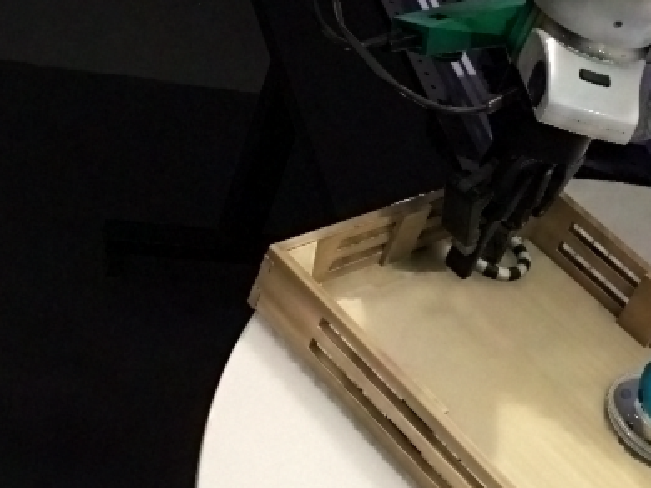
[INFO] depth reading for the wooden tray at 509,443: 0.915 m
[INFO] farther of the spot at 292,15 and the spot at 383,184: the spot at 292,15
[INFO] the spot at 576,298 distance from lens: 1.064 m
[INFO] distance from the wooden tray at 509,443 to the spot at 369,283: 0.161 m
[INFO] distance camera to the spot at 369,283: 0.997 m
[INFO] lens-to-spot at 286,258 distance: 0.906 m
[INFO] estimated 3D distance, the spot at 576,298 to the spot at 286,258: 0.274 m
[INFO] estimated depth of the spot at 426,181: 1.334 m
